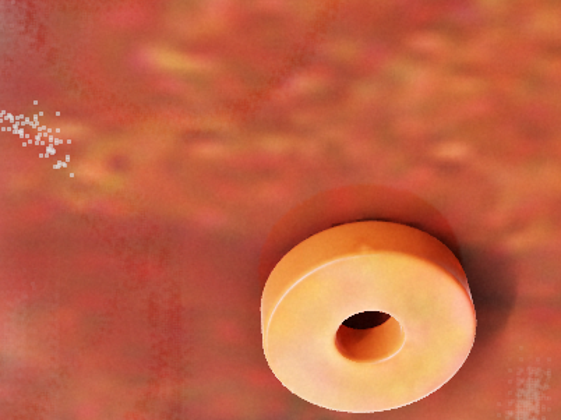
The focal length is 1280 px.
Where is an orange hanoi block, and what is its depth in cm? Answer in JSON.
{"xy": [331, 367], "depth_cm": 18.7}
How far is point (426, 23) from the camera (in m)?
0.16
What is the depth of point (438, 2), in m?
0.16
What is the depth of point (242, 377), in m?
0.20
